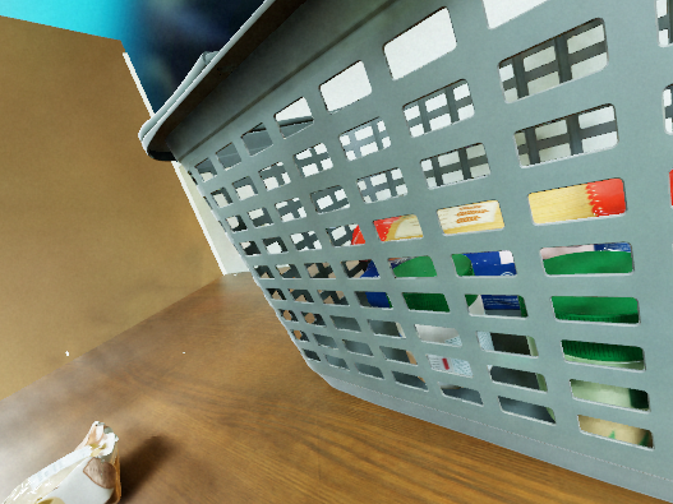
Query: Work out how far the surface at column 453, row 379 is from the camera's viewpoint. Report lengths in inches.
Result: 7.2 inches
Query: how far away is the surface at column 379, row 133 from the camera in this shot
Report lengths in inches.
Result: 16.4 inches
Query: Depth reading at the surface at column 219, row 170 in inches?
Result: 8.8 inches
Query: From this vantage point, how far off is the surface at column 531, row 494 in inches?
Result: 6.8 inches
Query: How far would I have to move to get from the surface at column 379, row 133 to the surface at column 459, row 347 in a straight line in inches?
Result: 13.0 inches
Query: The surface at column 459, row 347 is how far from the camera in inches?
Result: 6.5 inches
